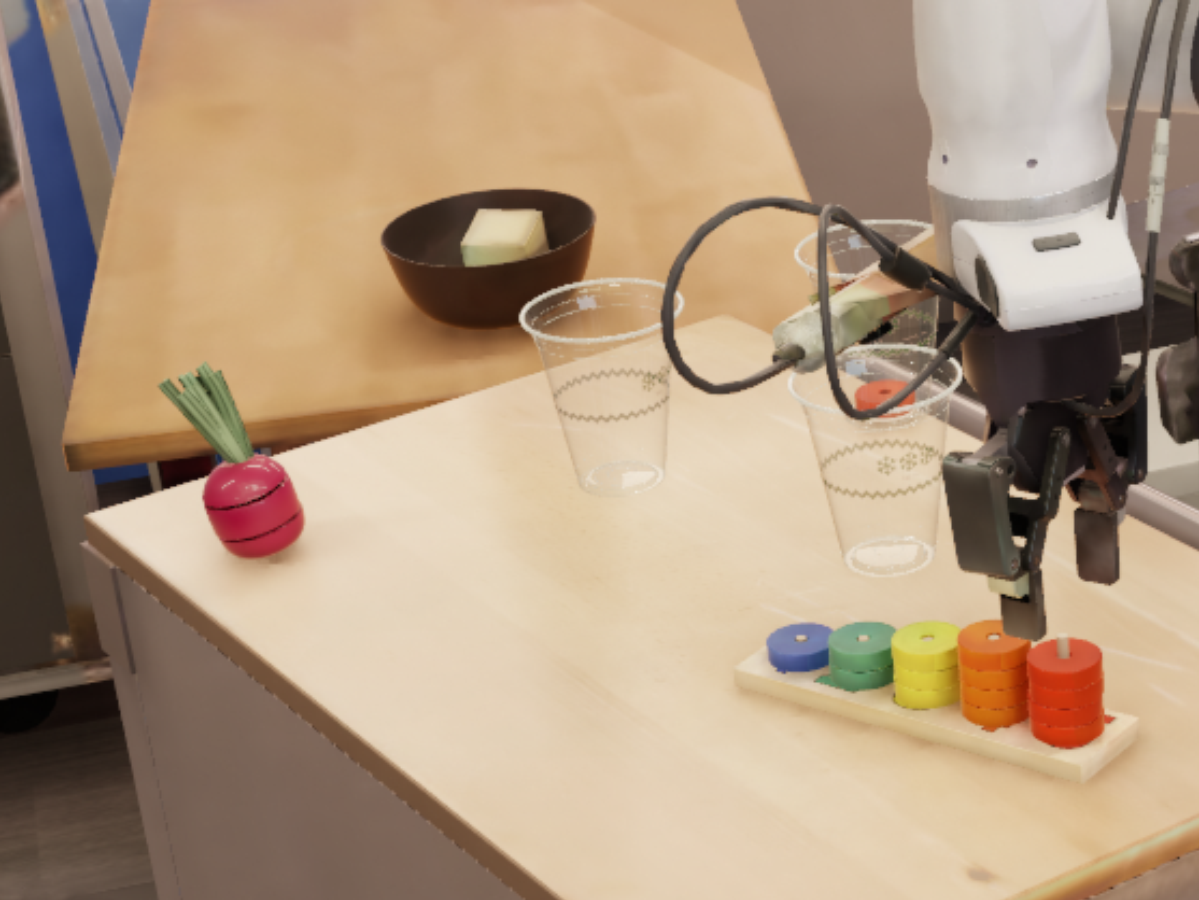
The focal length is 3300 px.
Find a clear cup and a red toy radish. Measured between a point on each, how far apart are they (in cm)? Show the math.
Clear cup: pixel (605, 420), depth ≈ 189.6 cm
Red toy radish: pixel (246, 474), depth ≈ 185.5 cm
Difference in the image plane ≈ 20.0 cm
Depth difference = 189.6 − 185.5 = 4.1 cm
Distance = √(difference in the image plane² + depth difference²) = √(20.0² + 4.1²) = 20.4 cm
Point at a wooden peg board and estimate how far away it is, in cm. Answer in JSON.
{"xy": [1079, 763], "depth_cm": 159.5}
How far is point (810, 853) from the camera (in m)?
1.56
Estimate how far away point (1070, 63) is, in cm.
144.2
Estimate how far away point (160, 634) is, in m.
1.90
